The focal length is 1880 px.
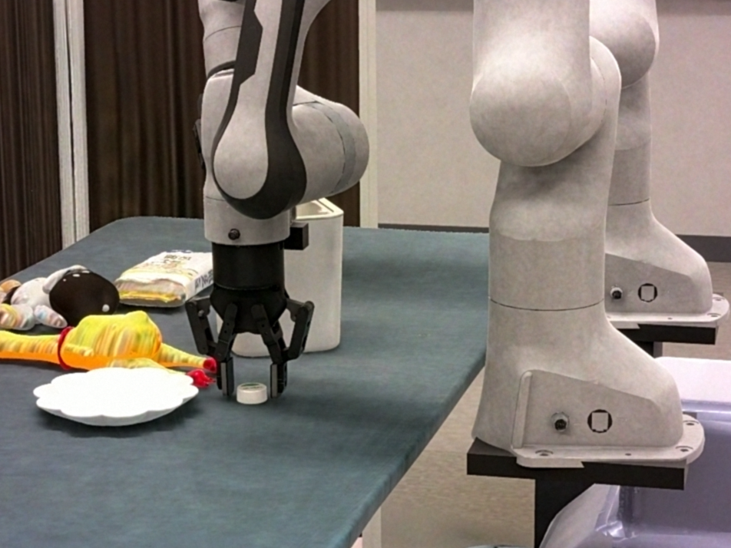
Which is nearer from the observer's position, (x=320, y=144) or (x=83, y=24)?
(x=320, y=144)

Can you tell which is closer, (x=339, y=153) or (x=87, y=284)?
(x=339, y=153)

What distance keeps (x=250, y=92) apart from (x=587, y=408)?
43.4cm

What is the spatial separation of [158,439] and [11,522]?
247 mm

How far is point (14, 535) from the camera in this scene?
1.62m

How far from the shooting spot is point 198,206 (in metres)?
3.09

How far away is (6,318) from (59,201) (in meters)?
0.79

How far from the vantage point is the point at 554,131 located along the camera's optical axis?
64.45 inches

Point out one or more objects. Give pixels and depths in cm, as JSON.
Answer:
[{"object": "white flower-shaped plate", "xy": [106, 391], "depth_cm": 201.1}, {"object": "yellow rubber chicken", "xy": [111, 348], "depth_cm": 205.5}]

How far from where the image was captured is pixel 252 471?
1776 millimetres

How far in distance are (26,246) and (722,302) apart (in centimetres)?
113.5

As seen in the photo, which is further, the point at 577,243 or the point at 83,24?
the point at 83,24

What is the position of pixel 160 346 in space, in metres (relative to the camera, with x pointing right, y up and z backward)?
(-0.228, -0.081, -2.095)

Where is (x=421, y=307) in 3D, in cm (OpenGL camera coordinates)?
(7.0, -4.2, -236.7)

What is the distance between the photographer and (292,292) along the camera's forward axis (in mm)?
2141

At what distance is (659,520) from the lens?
1.98 m

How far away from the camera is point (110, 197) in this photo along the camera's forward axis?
3.05 meters

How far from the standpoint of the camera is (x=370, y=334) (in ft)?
7.37
